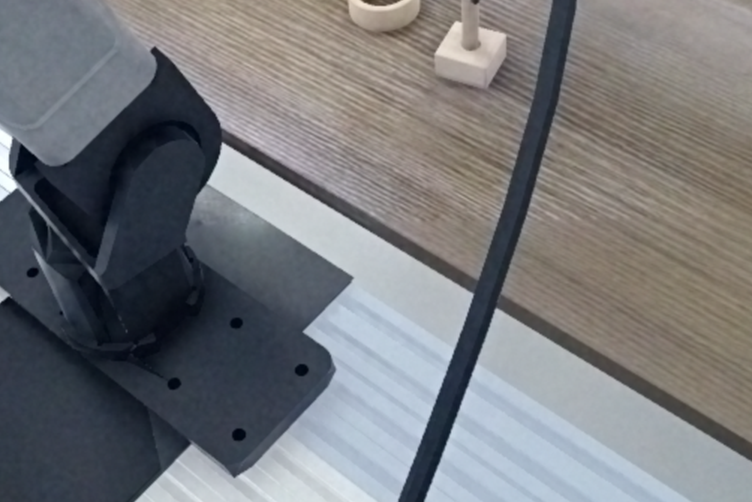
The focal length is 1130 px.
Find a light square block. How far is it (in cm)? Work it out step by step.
Location: (447, 63)
Edges: (440, 46), (501, 63)
Apparent span = sqrt((501 - 440)^2 + (63 - 46)^2) = 63 px
Real span ≈ 3.4 cm
Depth = focal length * real span / apparent span = 1130 * 3.4 / 63 = 61.0 cm
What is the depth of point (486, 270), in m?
0.18
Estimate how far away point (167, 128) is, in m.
0.43
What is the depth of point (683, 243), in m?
0.52
